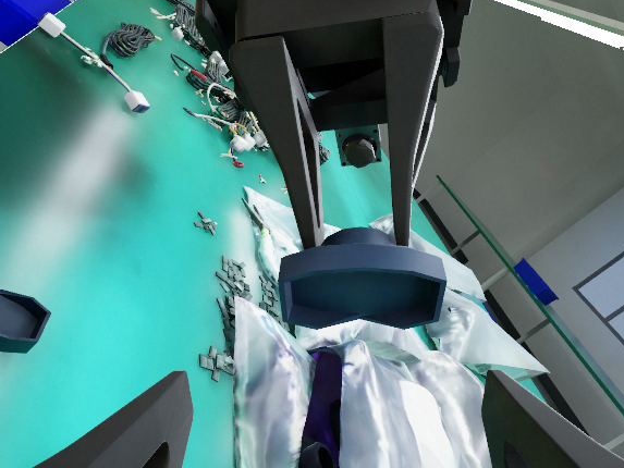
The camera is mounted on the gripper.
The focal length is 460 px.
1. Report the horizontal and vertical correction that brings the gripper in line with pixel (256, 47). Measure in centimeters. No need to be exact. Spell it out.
Left by three centimetres and up by seven centimetres
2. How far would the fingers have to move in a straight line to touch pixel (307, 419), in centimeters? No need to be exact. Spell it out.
Thirty centimetres
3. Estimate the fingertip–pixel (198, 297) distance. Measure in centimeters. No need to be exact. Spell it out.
Thirty centimetres
